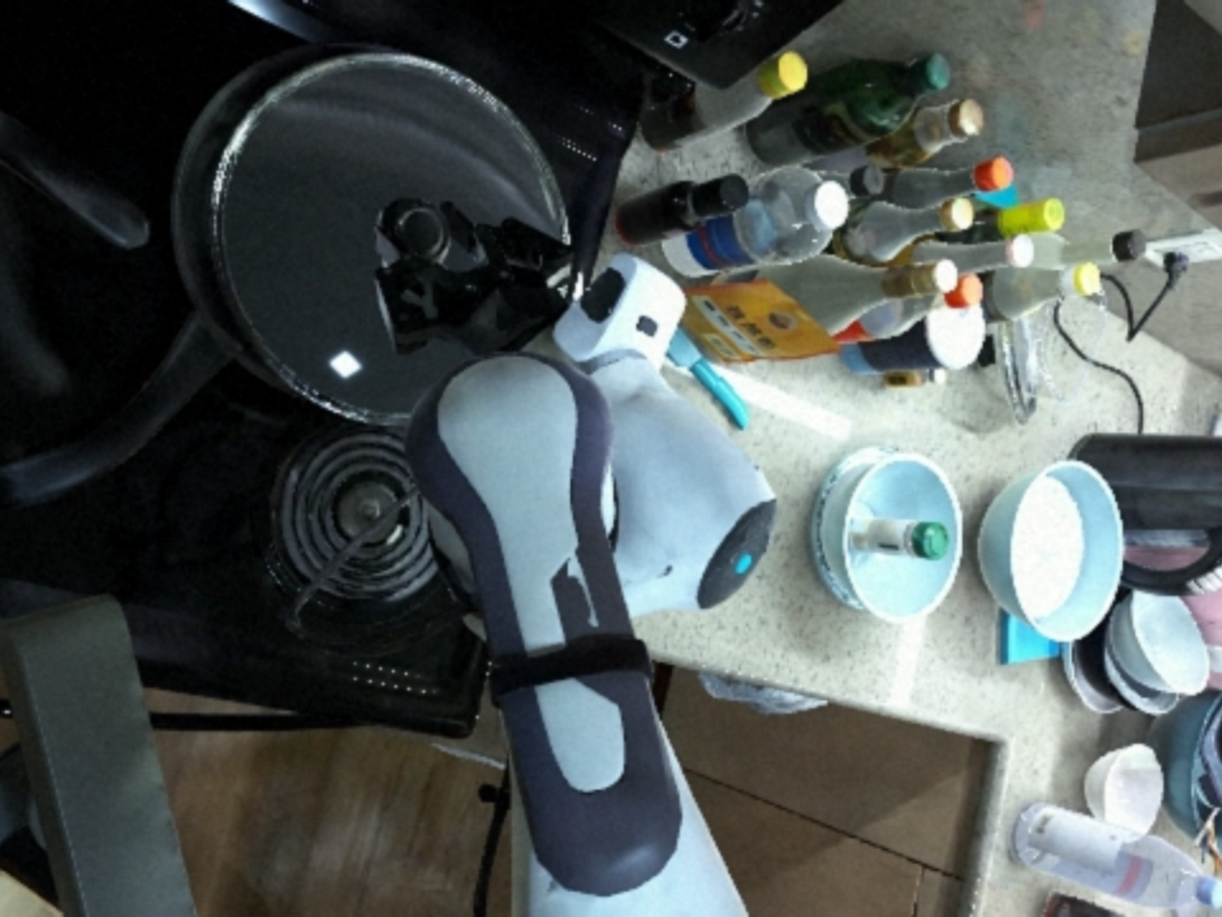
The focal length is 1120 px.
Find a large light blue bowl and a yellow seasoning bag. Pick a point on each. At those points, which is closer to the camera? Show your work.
Large light blue bowl: pixel (1057, 627), depth ~ 138.2 cm
Yellow seasoning bag: pixel (726, 332), depth ~ 112.3 cm
Depths: 112.3 < 138.2
Closer to the camera: yellow seasoning bag
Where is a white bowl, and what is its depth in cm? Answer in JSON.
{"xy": [1136, 775], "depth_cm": 154.1}
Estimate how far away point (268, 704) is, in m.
0.87
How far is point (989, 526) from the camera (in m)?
1.35
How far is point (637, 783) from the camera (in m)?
0.44
